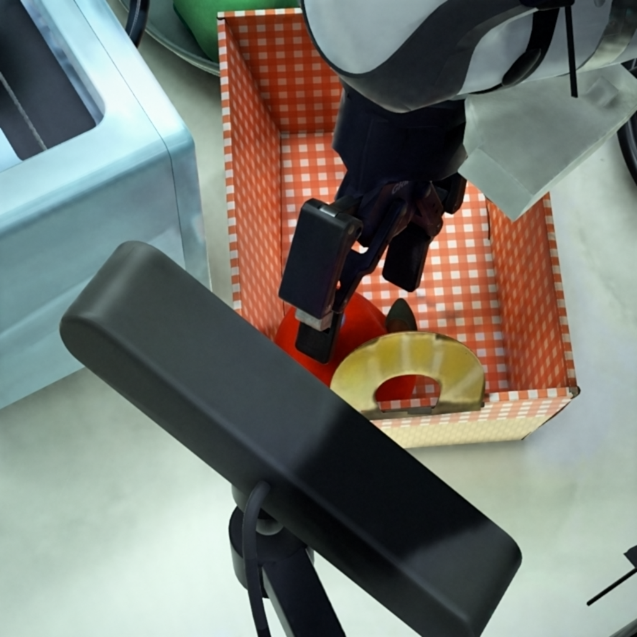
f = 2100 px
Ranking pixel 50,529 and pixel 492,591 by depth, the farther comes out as pixel 50,529.
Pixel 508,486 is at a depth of 118.9 cm.
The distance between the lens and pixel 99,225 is 108.1 cm.
